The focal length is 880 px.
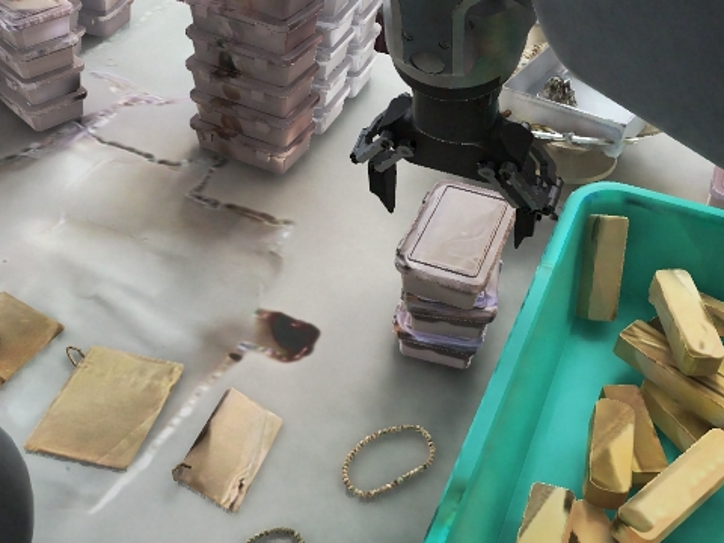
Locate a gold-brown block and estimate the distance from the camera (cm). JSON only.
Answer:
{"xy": [602, 465], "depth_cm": 56.0}

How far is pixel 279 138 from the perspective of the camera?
81.7 cm

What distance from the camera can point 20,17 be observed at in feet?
2.650

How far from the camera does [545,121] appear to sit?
74.6cm

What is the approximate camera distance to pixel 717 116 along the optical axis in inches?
10.34

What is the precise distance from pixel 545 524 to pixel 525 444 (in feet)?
0.271

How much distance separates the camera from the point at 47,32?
831mm

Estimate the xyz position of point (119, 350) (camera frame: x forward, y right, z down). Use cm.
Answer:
(67.1, -18.6, 6.1)

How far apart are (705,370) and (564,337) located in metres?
0.112

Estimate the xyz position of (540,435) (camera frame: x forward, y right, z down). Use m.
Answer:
(0.623, 0.127, 0.116)

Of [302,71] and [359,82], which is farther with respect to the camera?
[359,82]

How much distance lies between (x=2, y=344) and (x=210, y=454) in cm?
19.7

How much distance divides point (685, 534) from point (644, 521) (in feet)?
0.193

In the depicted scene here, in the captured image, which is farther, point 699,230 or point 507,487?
point 699,230

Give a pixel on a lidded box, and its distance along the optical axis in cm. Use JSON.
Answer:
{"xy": [246, 115], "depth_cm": 81.2}

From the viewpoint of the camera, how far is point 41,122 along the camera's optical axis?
878 mm

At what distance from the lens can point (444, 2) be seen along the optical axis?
36.3 cm

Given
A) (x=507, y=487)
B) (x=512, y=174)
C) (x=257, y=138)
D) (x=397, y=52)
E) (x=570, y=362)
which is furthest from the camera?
(x=257, y=138)

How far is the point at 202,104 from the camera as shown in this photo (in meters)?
0.826

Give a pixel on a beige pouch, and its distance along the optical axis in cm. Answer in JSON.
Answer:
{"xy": [119, 391], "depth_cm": 64.1}
